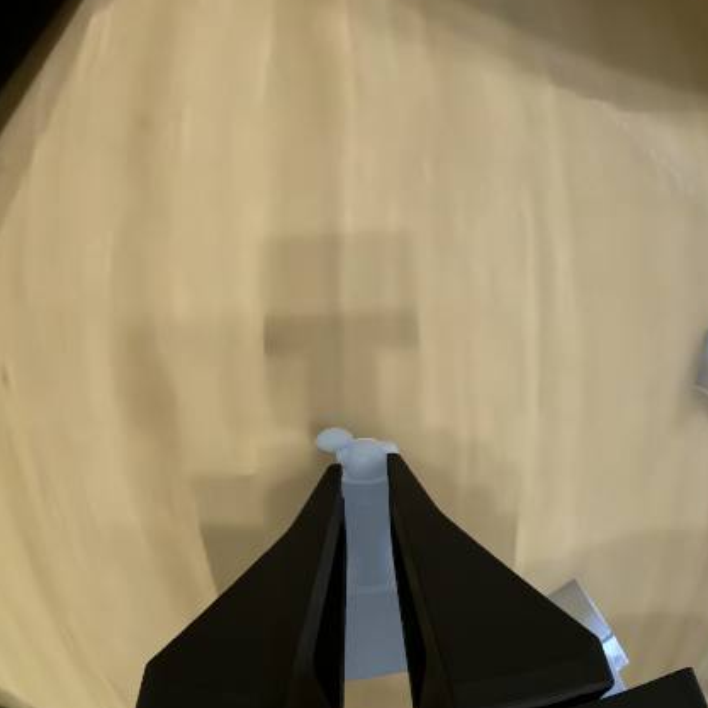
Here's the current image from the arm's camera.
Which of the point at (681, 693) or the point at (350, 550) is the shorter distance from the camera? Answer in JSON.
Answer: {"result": "point at (681, 693)"}
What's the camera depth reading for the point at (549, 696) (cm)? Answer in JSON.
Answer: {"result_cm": 3.3}
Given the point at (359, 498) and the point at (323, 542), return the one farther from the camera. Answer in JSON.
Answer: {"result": "point at (359, 498)"}
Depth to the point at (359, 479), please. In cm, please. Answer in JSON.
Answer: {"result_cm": 10.8}
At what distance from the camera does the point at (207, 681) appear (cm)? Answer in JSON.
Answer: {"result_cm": 4.0}
